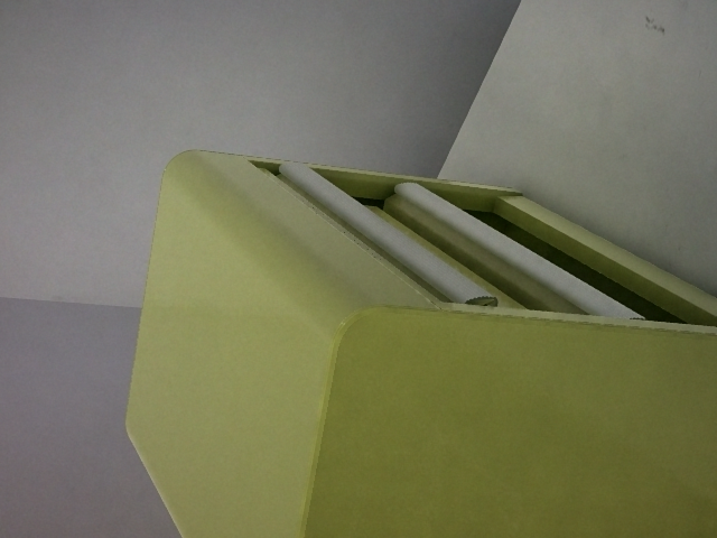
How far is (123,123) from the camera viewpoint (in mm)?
933

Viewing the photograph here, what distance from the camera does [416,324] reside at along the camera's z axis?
0.54 meters

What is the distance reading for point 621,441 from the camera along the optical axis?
0.58 meters

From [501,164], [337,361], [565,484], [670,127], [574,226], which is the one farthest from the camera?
[501,164]

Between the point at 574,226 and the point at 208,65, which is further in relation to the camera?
the point at 208,65

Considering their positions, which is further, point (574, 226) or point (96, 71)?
point (96, 71)

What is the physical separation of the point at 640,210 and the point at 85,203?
0.39 meters

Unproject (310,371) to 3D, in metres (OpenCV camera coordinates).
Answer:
(-0.017, 0.036, 0.549)

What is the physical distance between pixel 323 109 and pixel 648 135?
282mm

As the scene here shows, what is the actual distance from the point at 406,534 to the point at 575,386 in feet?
0.27

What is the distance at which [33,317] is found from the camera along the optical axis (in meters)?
1.01

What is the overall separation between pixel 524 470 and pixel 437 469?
0.04 meters

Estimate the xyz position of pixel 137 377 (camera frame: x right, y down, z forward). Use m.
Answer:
(-0.113, 0.055, 0.794)

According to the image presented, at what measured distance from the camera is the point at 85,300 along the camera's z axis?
1031mm

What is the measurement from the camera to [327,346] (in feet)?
1.76

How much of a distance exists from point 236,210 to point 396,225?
0.379 feet

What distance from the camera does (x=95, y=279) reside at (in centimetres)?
101.9

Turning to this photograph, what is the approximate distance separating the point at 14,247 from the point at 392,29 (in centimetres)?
27.6

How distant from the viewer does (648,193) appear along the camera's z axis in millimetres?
721

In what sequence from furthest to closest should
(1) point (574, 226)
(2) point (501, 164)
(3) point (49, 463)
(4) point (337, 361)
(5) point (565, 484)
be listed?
(3) point (49, 463) > (2) point (501, 164) > (1) point (574, 226) > (5) point (565, 484) > (4) point (337, 361)

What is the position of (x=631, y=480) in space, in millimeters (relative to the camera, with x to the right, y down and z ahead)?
(102, 79, 585)

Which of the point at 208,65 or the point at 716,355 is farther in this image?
the point at 208,65

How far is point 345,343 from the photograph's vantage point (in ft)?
1.75
